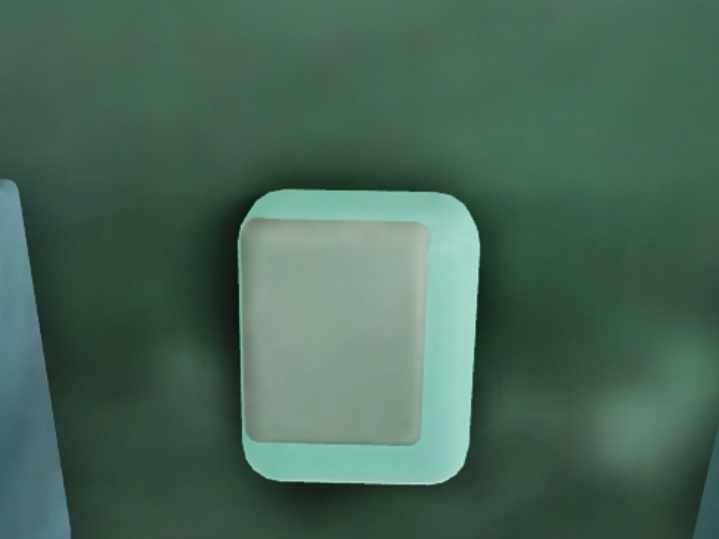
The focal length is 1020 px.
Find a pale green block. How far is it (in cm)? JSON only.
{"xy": [318, 312], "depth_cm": 8.2}
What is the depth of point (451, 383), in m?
0.084
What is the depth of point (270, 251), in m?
0.080
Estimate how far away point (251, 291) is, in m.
0.082
